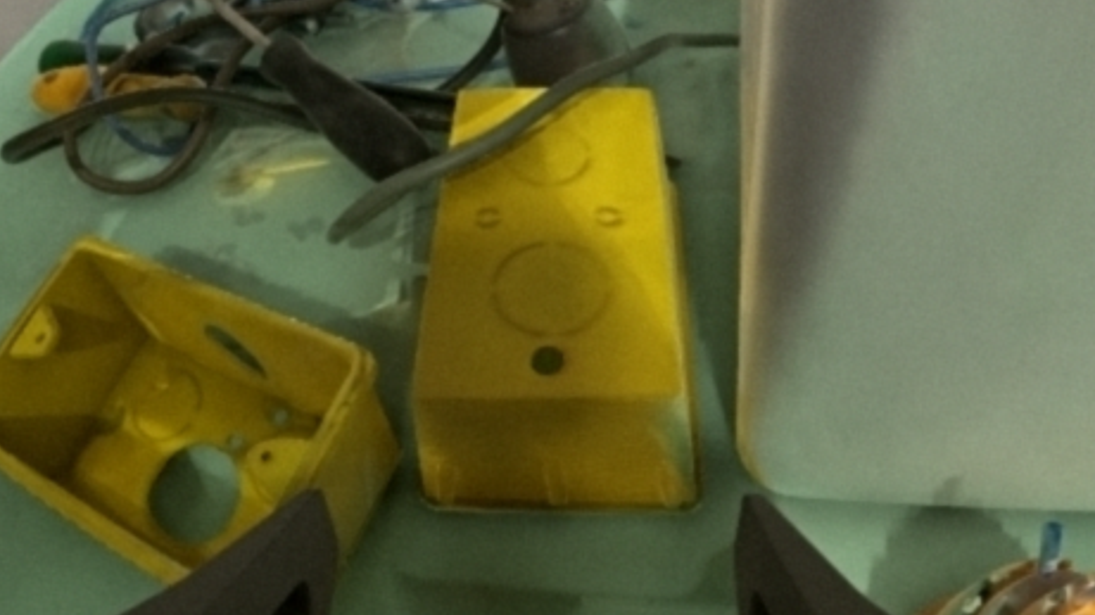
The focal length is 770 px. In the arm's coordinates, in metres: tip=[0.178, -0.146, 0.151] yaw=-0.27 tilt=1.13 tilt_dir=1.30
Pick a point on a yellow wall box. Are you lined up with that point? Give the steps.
Yellow wall box: at (552, 229)
Where the gripper would land if lowered vertically: (552, 612)
Offset right in the image ≈ 0.000 m
Offset up in the image ≈ 0.078 m
Image right, in the arm's axes = (cos(yaw), sin(yaw)) = (cos(-0.27), sin(-0.27)) = (0.964, -0.267)
Image up, in the arm's axes = (-sin(yaw), cos(yaw)) = (0.267, 0.964)
Move = offset right × image right + offset up × image up = 0.000 × (0.964, -0.267) + 0.078 × (0.267, 0.964) = (0.021, 0.075) m
New position = tip + move = (0.178, -0.146) + (0.021, 0.075) = (0.199, -0.071) m
Distance to move = √(0.021² + 0.075²) = 0.078 m
Lined up (within 0.02 m)? 0.078 ≥ 0.02, so no
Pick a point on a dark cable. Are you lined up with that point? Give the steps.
Dark cable: at (478, 146)
Where the gripper would land if lowered vertically: (552, 612)
Offset right in the image ≈ -0.018 m
Offset up in the image ≈ 0.094 m
Image right, in the arm's axes = (cos(yaw), sin(yaw)) = (cos(-0.27), sin(-0.27)) = (0.964, -0.267)
Image up, in the arm's axes = (-sin(yaw), cos(yaw)) = (0.267, 0.964)
Move = offset right × image right + offset up × image up = -0.018 × (0.964, -0.267) + 0.094 × (0.267, 0.964) = (0.008, 0.095) m
New position = tip + move = (0.178, -0.146) + (0.008, 0.095) = (0.186, -0.051) m
Distance to move = √(0.008² + 0.095²) = 0.095 m
Lined up (within 0.02 m)? 0.095 ≥ 0.02, so no
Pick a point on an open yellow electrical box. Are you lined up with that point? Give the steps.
Open yellow electrical box: at (129, 335)
Where the gripper would land if lowered vertically: (552, 612)
Offset right in the image ≈ -0.132 m
Offset up in the image ≈ 0.071 m
Image right, in the arm's axes = (cos(yaw), sin(yaw)) = (cos(-0.27), sin(-0.27)) = (0.964, -0.267)
Image up, in the arm's axes = (-sin(yaw), cos(yaw)) = (0.267, 0.964)
Move = offset right × image right + offset up × image up = -0.132 × (0.964, -0.267) + 0.071 × (0.267, 0.964) = (-0.108, 0.104) m
New position = tip + move = (0.178, -0.146) + (-0.108, 0.104) = (0.070, -0.042) m
Distance to move = √((-0.108)² + 0.104²) = 0.150 m
Lined up (within 0.02 m)? 0.150 ≥ 0.02, so no
